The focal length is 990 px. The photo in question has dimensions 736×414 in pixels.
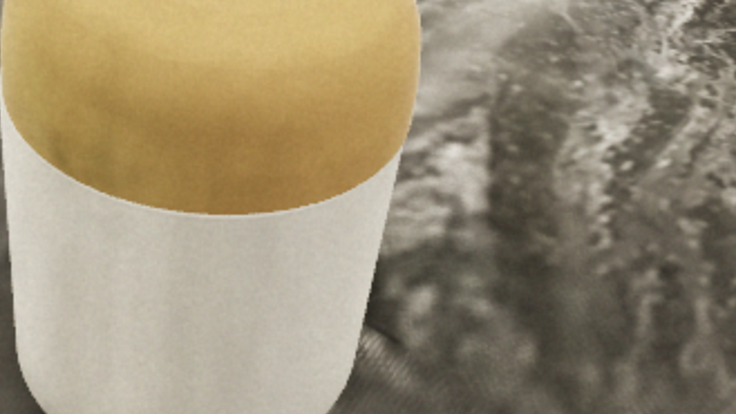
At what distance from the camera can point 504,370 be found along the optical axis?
27.8 cm

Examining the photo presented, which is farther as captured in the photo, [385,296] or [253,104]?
[385,296]

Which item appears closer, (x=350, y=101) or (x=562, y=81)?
(x=350, y=101)

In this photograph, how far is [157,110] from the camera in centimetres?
17.0

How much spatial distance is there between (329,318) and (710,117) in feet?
0.777

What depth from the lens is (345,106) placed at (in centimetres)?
18.1

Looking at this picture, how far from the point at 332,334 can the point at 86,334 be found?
0.054 meters

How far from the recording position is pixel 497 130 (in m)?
0.363

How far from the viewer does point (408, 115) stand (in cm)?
20.4

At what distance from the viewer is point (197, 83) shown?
0.169 meters

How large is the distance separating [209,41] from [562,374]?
6.21 inches

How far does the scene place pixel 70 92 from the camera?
0.571 ft

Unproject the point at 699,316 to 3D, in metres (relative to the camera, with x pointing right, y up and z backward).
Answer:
(0.104, -0.034, -0.308)

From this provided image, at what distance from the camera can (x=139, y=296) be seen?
0.198 m

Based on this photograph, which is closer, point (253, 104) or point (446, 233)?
point (253, 104)

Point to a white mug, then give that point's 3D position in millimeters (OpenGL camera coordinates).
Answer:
(164, 233), at (-38, -5, -186)

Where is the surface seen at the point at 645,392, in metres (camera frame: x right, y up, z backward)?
(0.079, -0.053, -0.281)

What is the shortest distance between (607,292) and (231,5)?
17.7 cm
